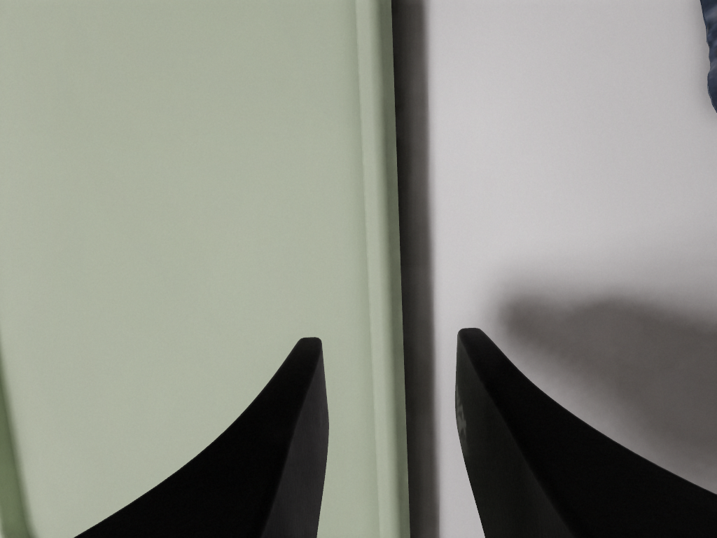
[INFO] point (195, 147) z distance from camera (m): 0.195
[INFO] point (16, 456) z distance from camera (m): 0.304
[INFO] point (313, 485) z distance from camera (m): 0.093
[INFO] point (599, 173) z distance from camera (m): 0.132
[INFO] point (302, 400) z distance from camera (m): 0.085
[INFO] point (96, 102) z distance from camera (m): 0.219
